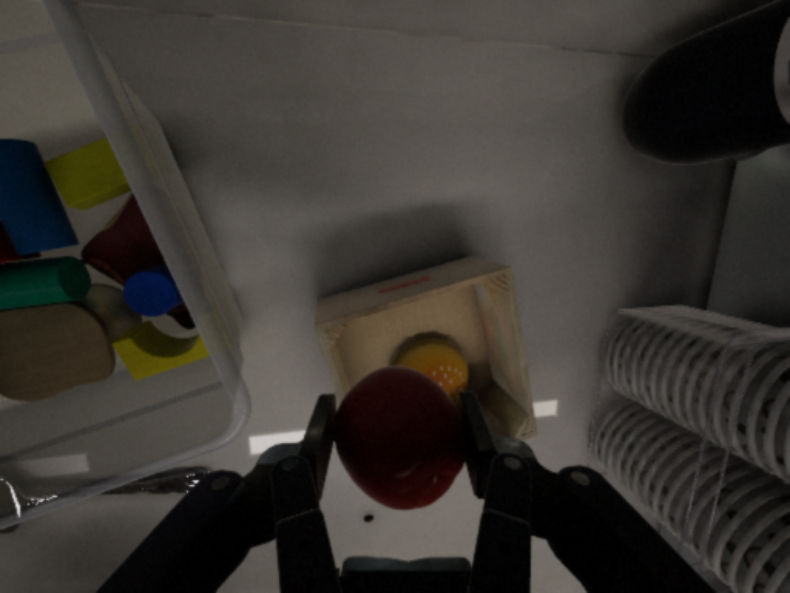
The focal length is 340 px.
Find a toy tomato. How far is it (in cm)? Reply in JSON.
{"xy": [423, 442], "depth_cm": 12.0}
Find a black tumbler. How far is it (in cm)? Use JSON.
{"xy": [715, 108], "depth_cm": 20.9}
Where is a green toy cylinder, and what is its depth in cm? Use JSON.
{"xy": [60, 288], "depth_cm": 20.3}
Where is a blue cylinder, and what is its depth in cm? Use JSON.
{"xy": [20, 173], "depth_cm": 19.1}
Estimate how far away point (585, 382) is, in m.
0.337
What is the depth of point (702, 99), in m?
0.213
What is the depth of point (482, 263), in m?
0.250
